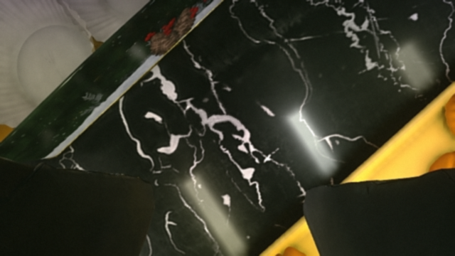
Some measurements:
> Q: how far are the fingertips from pixel [9, 35]?
6.8 inches.
> Along the approach axis, how far is pixel [406, 93] ahead of the jaws?
3.2 inches forward.
> Moving forward 3 inches along where it's aimed, does the hand stay short of pixel [404, 35]?
Yes.
> how much up/down does the arm need to go, in the gripper's frame, to face pixel [404, 35] straight on
1.2 inches up in the tool frame.
> how to center the jaws on pixel [406, 93]? left or right, up or down, how much
Move 4.1 inches to the right and 0.0 inches up.
> By how much, and which way, is pixel [404, 35] off to the side of the gripper?
About 4.1 inches to the right, I think.
